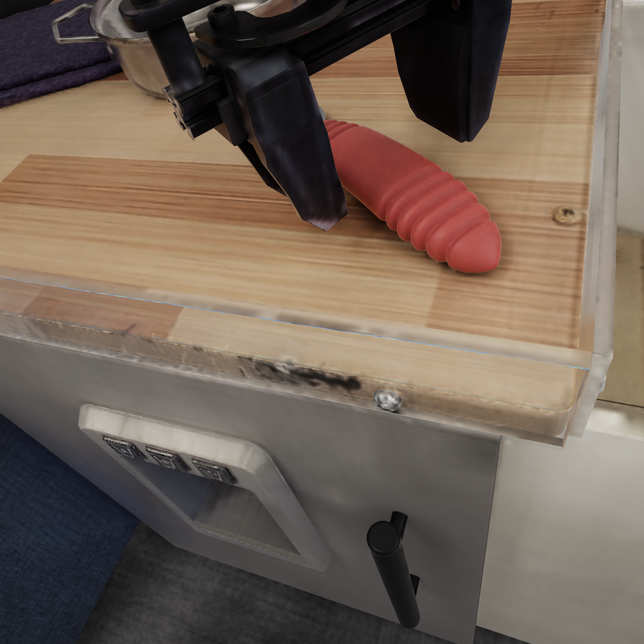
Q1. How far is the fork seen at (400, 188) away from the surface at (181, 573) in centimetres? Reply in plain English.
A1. The straight-line distance between the fork seen at (400, 188) and the surface at (181, 573) is 62.2cm.

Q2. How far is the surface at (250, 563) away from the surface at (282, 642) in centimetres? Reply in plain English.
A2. The straight-line distance between the surface at (250, 563) and the surface at (282, 642) is 10.3cm.

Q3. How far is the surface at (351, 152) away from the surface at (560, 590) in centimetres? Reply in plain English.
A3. The straight-line distance between the surface at (351, 152) and the surface at (560, 590) is 32.8cm.

